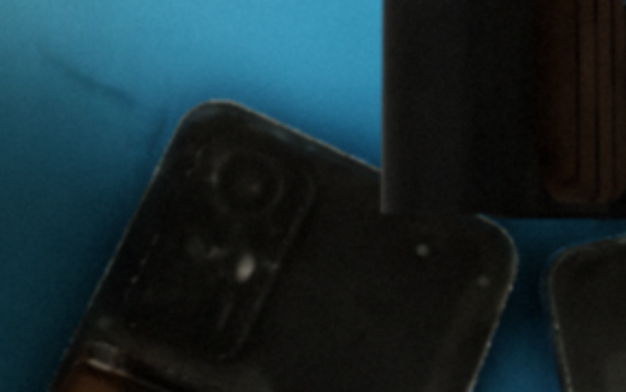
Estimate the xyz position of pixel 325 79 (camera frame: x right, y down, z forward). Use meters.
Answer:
(0.003, -0.025, 0.153)

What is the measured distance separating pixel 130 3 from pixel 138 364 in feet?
0.241

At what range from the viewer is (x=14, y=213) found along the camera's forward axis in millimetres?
146

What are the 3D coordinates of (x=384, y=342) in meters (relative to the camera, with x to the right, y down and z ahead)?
(0.014, 0.029, 0.139)

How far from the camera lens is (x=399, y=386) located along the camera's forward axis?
5.44 inches

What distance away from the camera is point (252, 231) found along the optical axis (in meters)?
0.136

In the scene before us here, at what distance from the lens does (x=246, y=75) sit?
0.497 ft

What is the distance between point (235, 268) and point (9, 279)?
4.5cm

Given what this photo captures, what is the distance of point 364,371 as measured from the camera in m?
0.138

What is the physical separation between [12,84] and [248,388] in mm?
77

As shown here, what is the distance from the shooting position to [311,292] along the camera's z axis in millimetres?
138

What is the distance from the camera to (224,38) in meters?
0.152

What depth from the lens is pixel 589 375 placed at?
0.484ft

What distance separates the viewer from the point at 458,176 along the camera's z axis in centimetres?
4.5

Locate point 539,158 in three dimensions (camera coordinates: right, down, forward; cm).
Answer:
(1.6, -0.3, 4.8)

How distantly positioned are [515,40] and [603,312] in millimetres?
120
